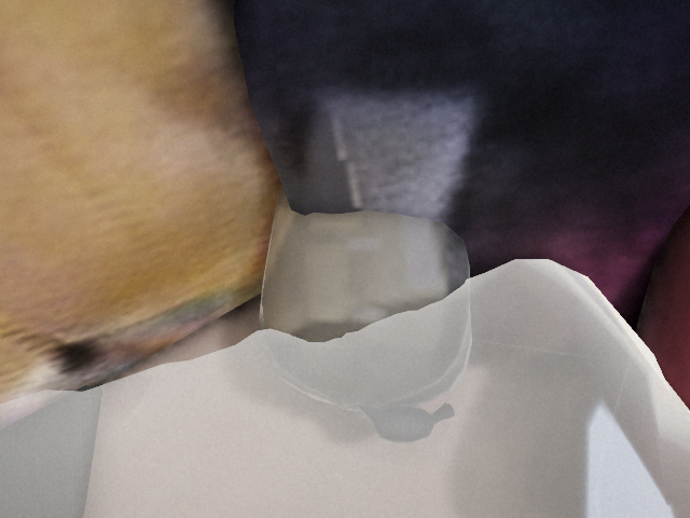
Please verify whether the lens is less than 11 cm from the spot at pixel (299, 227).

no

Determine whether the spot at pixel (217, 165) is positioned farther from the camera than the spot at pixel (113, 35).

yes

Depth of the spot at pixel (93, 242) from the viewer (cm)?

13.9

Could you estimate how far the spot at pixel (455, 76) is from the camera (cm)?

12.1

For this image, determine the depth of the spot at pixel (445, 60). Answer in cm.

11.8

